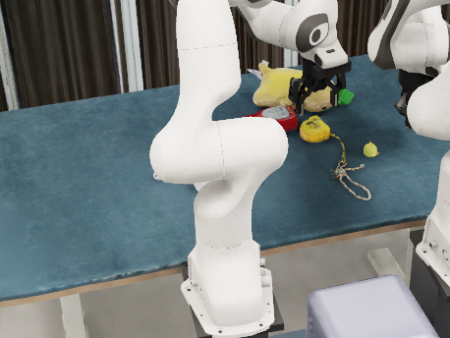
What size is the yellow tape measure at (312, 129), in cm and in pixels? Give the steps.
Physical size: about 7.4 cm
Edge pixels: (299, 129), (329, 129)
Size in the image = 329 - 299 = 30 px
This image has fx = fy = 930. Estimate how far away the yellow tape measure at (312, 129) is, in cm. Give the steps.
Distance = focal length * physical size / size in the image = 930 * 7.4 / 30 = 229.4 cm
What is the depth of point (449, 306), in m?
1.944
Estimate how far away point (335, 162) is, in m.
2.244
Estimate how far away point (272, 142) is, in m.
1.682
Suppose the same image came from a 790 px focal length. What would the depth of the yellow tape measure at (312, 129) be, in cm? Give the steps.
Distance = focal length * physical size / size in the image = 790 * 7.4 / 30 = 194.9 cm
